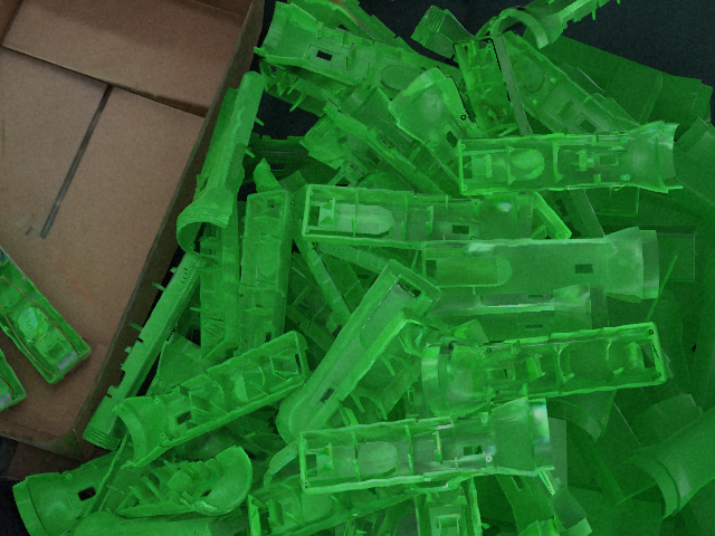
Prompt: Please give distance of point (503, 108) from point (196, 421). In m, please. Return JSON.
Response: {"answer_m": 0.33}

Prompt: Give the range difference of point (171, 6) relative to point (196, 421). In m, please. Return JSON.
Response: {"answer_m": 0.22}

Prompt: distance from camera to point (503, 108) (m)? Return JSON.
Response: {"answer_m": 1.39}

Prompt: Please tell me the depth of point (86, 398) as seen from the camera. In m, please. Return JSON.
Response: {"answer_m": 1.38}

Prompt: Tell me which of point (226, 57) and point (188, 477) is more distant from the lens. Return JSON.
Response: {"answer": "point (226, 57)"}

